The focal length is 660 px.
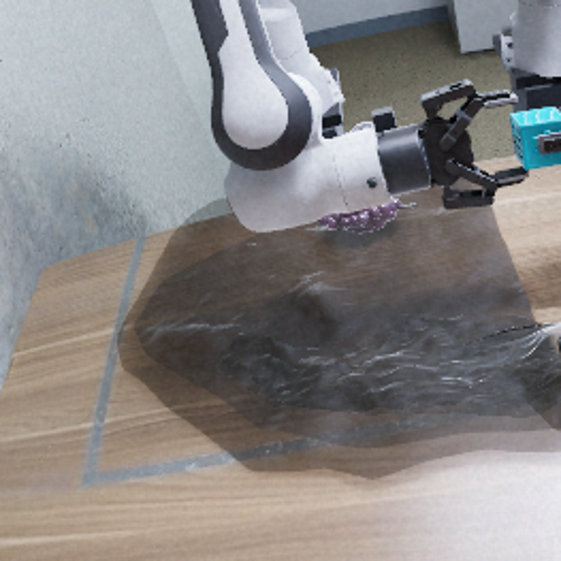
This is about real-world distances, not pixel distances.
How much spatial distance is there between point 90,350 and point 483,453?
623mm

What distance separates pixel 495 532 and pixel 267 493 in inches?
10.38

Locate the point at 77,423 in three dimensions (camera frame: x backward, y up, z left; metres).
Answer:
(-0.914, -0.193, 0.297)

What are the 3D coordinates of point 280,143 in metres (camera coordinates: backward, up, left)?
(-0.632, 0.131, 0.003)

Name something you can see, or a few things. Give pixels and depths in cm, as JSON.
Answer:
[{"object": "teal cube", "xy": [523, 135], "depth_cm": 67.8}, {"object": "dark netting", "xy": [303, 372], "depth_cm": 81.7}]

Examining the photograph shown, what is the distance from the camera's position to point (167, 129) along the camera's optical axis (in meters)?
1.983

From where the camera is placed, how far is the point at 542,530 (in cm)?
58.9

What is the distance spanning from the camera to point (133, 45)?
5.940 ft

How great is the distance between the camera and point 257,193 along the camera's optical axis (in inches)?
28.89

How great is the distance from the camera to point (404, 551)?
0.627m

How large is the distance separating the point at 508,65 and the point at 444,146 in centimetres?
59.2

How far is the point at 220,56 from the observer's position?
62.9cm

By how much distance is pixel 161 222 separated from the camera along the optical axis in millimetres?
1830

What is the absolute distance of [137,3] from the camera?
1870mm
